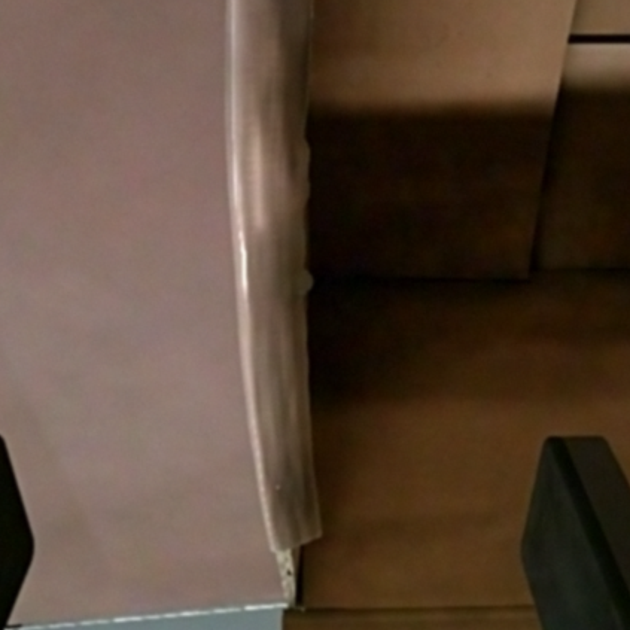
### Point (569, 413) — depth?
27.2 cm

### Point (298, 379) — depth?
16.8 cm

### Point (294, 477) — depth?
18.4 cm

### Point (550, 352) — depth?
30.6 cm

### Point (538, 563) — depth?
8.8 cm

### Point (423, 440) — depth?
26.0 cm

